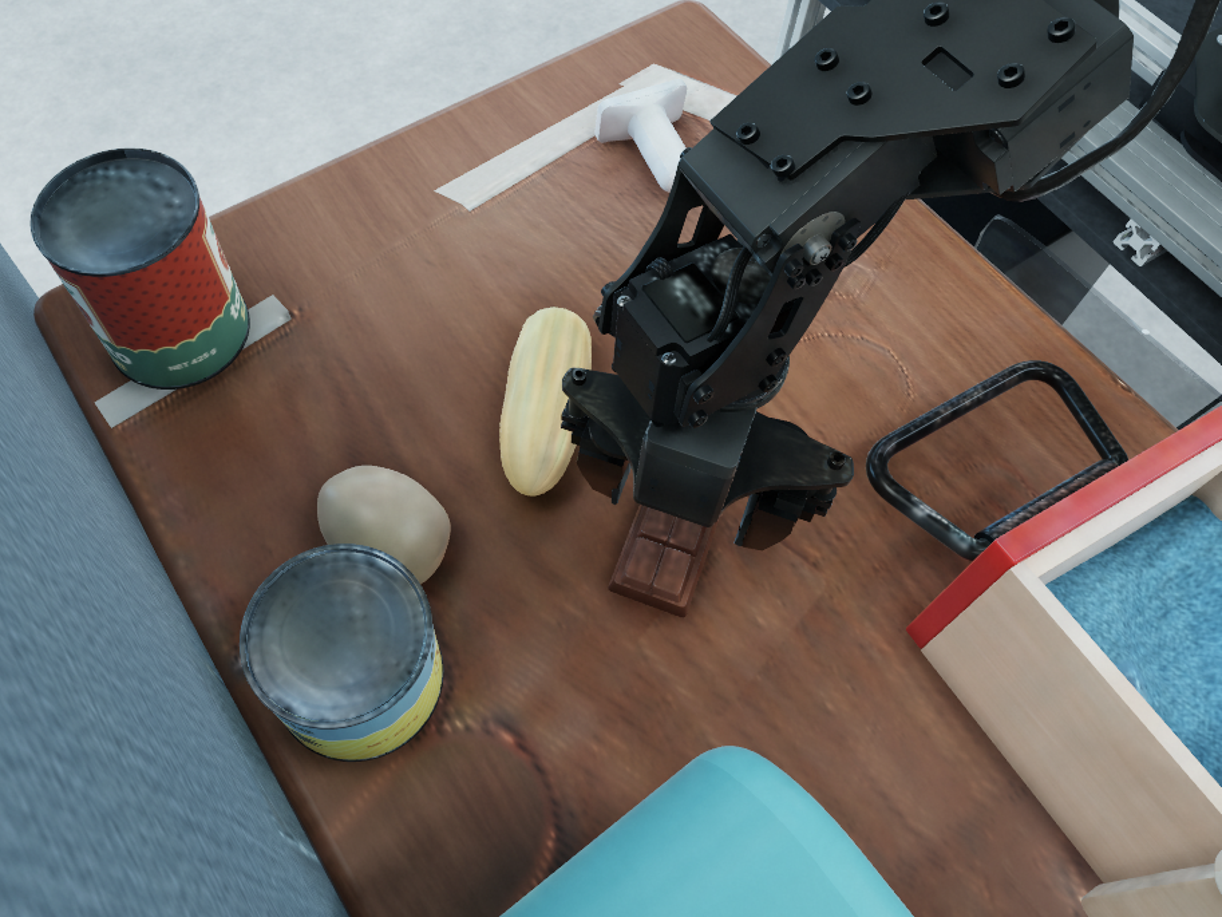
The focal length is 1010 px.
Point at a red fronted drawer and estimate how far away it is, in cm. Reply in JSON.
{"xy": [1029, 647], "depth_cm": 33.1}
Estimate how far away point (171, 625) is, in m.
0.340
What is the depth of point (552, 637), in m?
0.398
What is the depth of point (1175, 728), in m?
0.342
